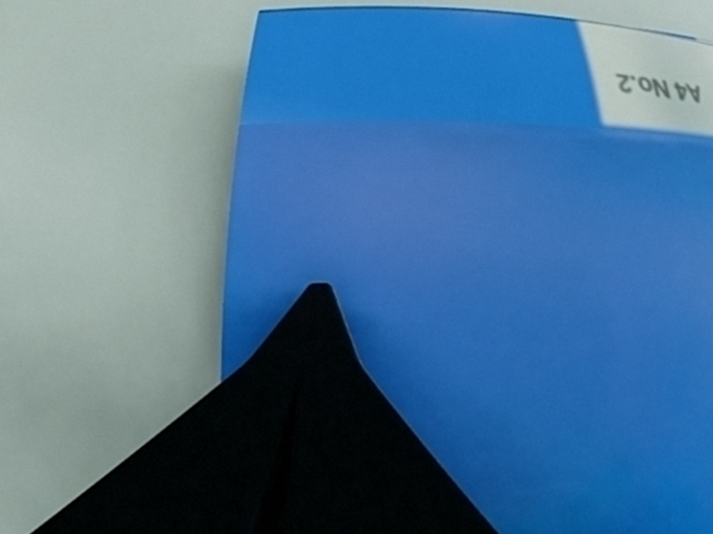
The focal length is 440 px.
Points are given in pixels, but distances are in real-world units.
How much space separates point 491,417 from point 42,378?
13.2 centimetres

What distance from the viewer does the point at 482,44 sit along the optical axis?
4.11 inches

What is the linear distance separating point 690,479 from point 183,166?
0.177 metres

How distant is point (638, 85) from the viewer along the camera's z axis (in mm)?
100

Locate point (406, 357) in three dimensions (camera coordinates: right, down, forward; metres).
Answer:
(0.011, 0.020, 0.096)

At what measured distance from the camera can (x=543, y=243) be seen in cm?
9.6

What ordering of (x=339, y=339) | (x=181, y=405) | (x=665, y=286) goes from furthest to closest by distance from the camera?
(x=181, y=405) → (x=665, y=286) → (x=339, y=339)

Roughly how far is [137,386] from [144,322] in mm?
19

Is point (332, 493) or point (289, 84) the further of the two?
point (289, 84)

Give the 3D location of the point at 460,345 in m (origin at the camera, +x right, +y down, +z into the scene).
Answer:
(0.023, 0.018, 0.095)

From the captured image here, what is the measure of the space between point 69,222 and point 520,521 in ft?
0.519

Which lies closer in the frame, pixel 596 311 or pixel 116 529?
pixel 116 529

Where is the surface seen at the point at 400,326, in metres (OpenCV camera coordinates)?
(0.010, 0.013, 0.096)

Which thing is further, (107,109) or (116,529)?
(107,109)

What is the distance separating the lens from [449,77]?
0.338 ft

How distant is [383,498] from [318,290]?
0.052 metres

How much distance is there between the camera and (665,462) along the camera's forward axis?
0.292 ft

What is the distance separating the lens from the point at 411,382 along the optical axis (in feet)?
0.312

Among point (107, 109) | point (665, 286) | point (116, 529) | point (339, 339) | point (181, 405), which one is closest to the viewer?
point (116, 529)

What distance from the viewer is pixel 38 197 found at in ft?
0.417

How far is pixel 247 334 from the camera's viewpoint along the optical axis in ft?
0.320

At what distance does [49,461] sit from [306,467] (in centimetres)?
12.5

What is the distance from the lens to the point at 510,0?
14.7cm
